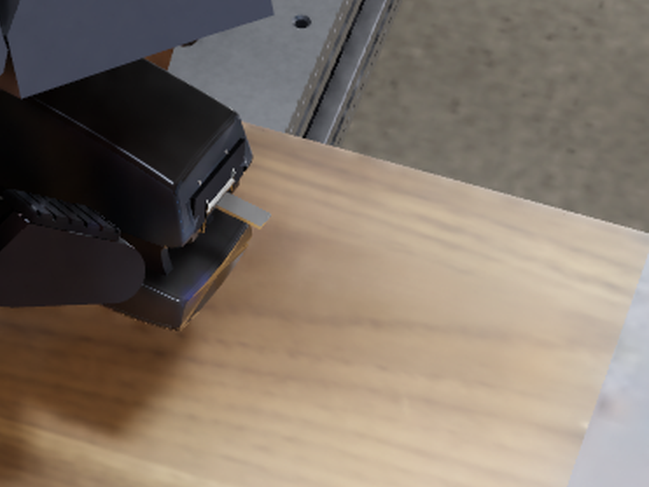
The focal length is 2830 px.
pixel (483, 48) distance from viewpoint = 1.97 m
pixel (499, 20) depth from viewpoint = 1.99 m
far object pixel (74, 293) vs pixel (182, 56) = Pixel (182, 56)
